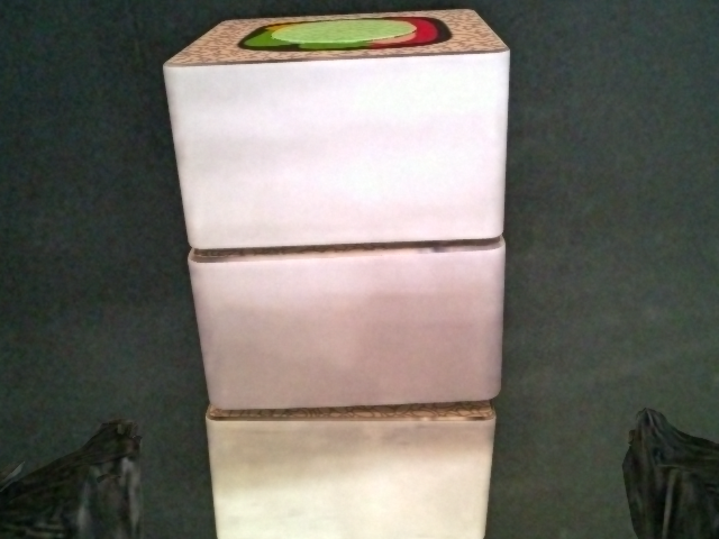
Q1. For the white block near column 271, row 166 and the spot at column 581, row 256, whose distance to the camera is larger?
A1. the spot at column 581, row 256

Q2. Could you figure out which of the spot at column 355, row 523 and the spot at column 581, row 466 is farther away?
A2. The spot at column 581, row 466, it's more distant.

Q3. Need to know how much deeper the spot at column 680, row 69 is than the spot at column 404, row 336. [inches]
A3. The spot at column 680, row 69 sits 0.9 inches further back.

Q4. How far into the scene is the spot at column 710, row 163, counting from the camera (inches)?
A4. That's 4.9 inches.

Q5. Find the distance between the spot at column 142, row 119 and the camera. [inches]
A5. The spot at column 142, row 119 sits about 4.8 inches away.

Q6. Measure how far the spot at column 142, row 119 and the white block near column 271, row 166 are from each other. [inches]
A6. Somewhere around 1.8 inches.

